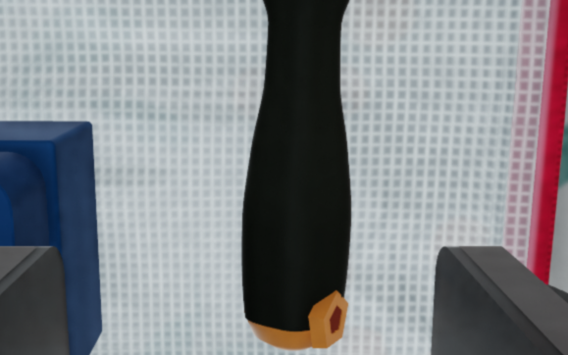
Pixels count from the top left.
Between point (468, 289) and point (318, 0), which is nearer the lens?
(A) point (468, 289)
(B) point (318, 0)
(A) point (468, 289)
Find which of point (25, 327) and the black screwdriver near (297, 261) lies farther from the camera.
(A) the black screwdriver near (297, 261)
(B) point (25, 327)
(A) the black screwdriver near (297, 261)
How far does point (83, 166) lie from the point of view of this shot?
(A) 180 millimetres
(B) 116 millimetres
(A) 180 millimetres
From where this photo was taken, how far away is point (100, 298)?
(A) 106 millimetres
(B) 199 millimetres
(B) 199 millimetres
